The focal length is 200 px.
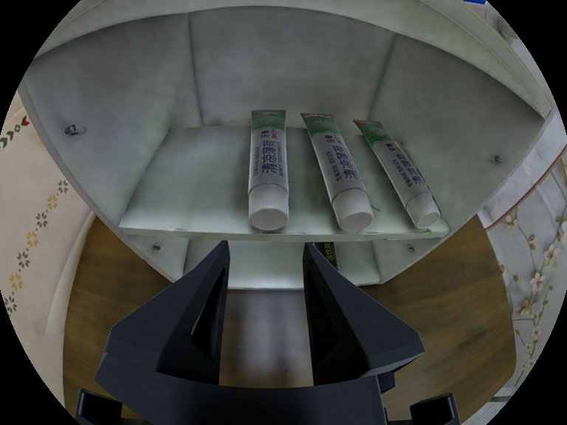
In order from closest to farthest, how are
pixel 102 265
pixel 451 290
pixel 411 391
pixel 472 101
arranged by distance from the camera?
pixel 472 101 < pixel 411 391 < pixel 102 265 < pixel 451 290

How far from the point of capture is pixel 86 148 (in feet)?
0.27

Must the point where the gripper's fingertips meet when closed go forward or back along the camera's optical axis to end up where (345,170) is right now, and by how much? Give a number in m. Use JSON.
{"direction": "forward", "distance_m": 0.032}

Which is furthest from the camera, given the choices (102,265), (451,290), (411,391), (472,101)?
(451,290)

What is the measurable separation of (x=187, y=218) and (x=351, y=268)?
0.804 ft

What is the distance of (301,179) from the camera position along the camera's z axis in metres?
0.17

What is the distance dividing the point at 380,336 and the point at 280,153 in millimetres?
139

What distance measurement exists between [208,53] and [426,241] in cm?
38.2

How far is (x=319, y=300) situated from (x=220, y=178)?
0.405ft

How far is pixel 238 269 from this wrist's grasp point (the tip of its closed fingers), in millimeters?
184

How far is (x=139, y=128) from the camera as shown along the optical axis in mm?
145

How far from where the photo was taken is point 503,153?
0.09 metres

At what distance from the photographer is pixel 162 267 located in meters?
0.20

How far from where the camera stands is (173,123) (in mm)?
215

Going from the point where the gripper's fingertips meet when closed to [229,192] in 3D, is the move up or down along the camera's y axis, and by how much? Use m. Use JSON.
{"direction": "up", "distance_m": 0.036}

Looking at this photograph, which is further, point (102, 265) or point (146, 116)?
point (102, 265)

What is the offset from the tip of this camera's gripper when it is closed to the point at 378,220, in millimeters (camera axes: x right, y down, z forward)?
(87, -14, 42)

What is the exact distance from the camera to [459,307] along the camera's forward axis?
0.26m

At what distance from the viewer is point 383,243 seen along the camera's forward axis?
28.3cm

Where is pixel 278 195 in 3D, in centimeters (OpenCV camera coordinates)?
(-0.3, -1.1, 12.3)

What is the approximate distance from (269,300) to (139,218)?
0.664 ft

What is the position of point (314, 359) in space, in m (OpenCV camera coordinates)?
(0.015, 0.070, 0.077)

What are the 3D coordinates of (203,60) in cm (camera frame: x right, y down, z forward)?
(-12.0, -22.8, 22.7)

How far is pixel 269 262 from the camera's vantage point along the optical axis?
28.7cm

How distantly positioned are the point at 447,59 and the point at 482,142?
10.1 centimetres

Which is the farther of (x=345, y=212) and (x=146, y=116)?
(x=146, y=116)

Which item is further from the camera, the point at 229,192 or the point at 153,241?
the point at 153,241
